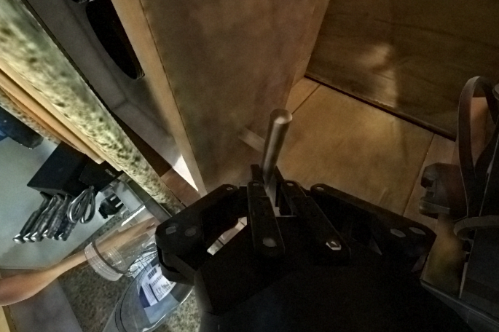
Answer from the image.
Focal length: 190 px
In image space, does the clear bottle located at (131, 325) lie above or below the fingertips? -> Below.
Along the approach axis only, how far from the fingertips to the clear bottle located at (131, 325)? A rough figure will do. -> Approx. 8cm.
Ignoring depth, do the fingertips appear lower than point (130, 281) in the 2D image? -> No.
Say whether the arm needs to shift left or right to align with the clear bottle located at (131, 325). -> Left.
